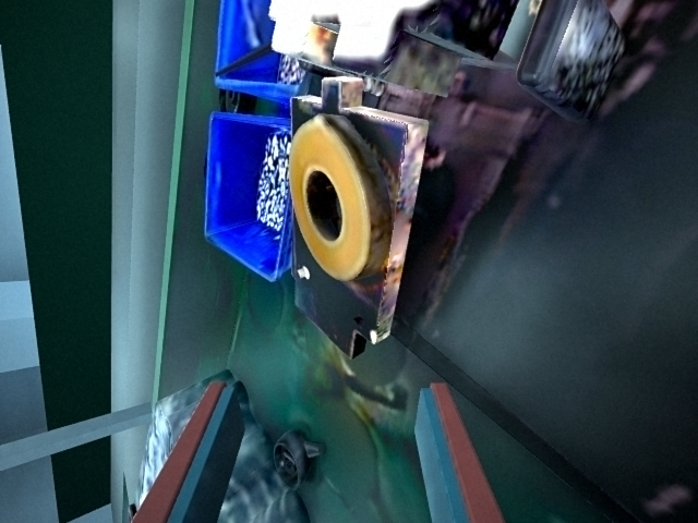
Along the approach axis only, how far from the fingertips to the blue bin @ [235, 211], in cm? About 25.2 centimeters.
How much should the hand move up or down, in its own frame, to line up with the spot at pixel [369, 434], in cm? Down: 14.9 centimeters.
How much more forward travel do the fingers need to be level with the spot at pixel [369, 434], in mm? About 88 millimeters.
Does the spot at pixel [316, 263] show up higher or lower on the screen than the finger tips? Higher.
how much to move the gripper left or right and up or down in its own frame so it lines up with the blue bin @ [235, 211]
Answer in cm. Left: 11.3 centimeters / down: 2.8 centimeters.
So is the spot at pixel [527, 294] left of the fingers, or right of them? Right.
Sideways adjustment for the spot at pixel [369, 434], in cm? Right: 2.1 centimeters.
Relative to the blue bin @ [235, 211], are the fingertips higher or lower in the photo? Lower.
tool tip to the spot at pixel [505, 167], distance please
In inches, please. About 4.7 inches.
